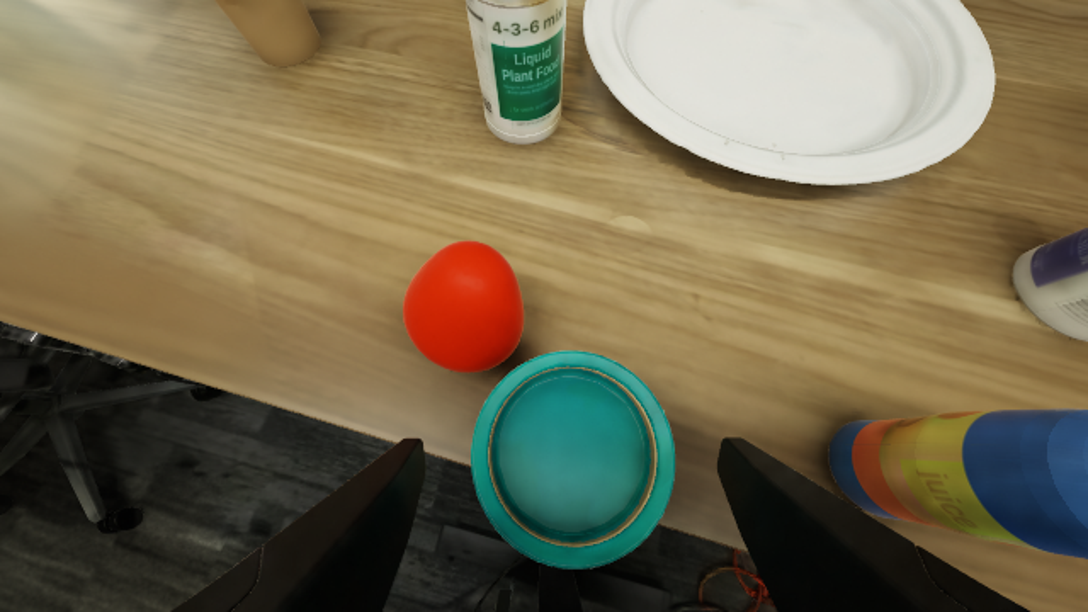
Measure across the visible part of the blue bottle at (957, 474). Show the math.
True size ~ 3.2 cm
Edge pixels: (957, 411), (957, 532)
Size in the image = 532 - 411 = 121 px
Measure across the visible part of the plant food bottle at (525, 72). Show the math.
True size ~ 3.9 cm
Edge pixels: (478, 72), (562, 72)
Size in the image = 562 - 478 = 84 px
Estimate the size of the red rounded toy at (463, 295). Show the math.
True size ~ 4.5 cm
Edge pixels: (463, 241), (463, 372)
Size in the image = 372 - 241 = 131 px
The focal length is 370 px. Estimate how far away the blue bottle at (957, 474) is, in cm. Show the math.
Distance from the camera = focal length * true size / size in the image = 370 * 3.2 / 121 = 9.8 cm
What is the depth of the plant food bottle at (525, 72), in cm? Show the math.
Distance from the camera = focal length * true size / size in the image = 370 * 3.9 / 84 = 17.2 cm
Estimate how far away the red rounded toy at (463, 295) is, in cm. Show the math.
Distance from the camera = focal length * true size / size in the image = 370 * 4.5 / 131 = 12.7 cm
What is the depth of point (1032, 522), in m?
0.08
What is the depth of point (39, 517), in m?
1.07
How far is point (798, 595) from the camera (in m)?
0.06
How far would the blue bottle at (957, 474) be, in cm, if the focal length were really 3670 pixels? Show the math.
Distance from the camera = focal length * true size / size in the image = 3670 * 3.2 / 121 = 97.1 cm
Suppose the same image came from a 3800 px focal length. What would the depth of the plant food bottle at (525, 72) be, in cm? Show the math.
Distance from the camera = focal length * true size / size in the image = 3800 * 3.9 / 84 = 176.4 cm
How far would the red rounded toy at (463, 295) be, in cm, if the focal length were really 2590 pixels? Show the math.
Distance from the camera = focal length * true size / size in the image = 2590 * 4.5 / 131 = 89.0 cm
